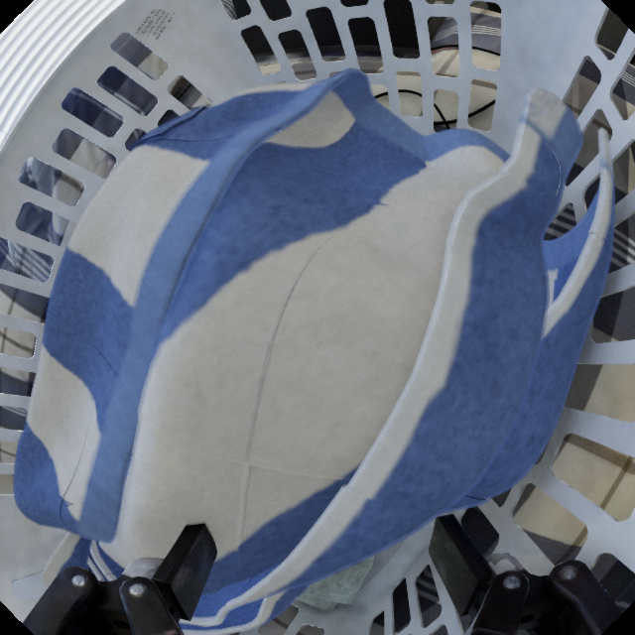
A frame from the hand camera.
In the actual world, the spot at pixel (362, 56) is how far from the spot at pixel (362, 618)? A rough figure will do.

68 centimetres

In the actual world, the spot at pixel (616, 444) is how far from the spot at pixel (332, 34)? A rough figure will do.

53 centimetres

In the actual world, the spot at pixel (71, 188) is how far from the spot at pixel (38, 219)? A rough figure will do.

9 centimetres

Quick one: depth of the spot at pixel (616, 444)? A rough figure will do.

6 centimetres

